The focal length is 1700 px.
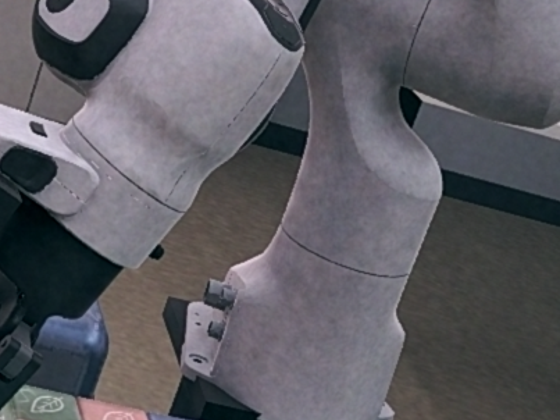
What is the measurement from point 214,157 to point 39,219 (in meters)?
0.109

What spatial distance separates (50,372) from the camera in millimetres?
1363

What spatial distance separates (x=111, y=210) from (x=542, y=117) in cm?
42.2

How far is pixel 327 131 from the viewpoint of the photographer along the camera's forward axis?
1317mm

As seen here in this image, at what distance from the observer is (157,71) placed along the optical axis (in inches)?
38.32

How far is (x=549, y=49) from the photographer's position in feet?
4.124

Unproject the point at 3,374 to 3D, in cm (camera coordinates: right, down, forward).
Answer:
(-16.1, 9.6, 98.6)

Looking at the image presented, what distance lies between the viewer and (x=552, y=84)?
126.2cm

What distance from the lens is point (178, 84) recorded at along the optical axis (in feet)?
3.179

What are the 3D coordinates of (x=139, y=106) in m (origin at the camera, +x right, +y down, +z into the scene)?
(-0.080, -0.059, 0.976)

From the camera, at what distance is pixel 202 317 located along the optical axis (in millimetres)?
1493

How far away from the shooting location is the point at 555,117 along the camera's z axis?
1.287 m

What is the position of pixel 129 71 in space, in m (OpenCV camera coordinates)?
(-0.087, -0.080, 0.984)

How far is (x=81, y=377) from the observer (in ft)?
4.503
